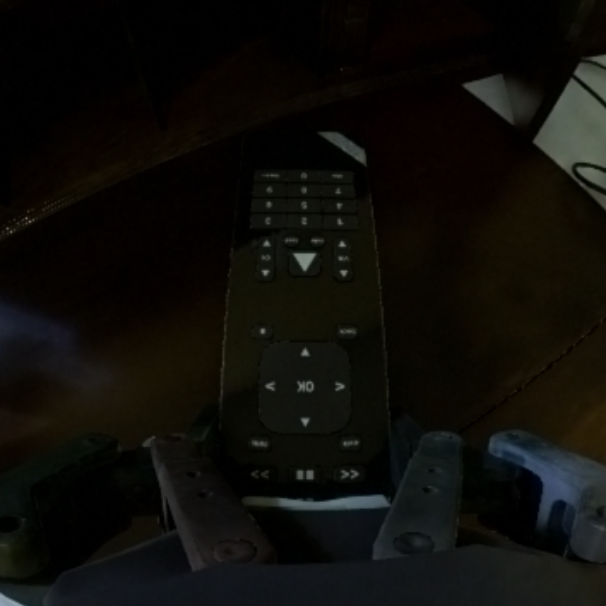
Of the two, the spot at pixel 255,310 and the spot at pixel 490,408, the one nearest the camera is the spot at pixel 255,310.
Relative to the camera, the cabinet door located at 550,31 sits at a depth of 191 mm.
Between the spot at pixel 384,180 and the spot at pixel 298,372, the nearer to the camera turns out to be the spot at pixel 298,372.
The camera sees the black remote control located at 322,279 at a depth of 149 mm.
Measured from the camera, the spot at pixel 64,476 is 74 mm away.
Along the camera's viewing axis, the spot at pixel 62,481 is 74 mm out.
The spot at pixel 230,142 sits 248 mm from the camera.
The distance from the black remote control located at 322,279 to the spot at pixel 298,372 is 35 mm.
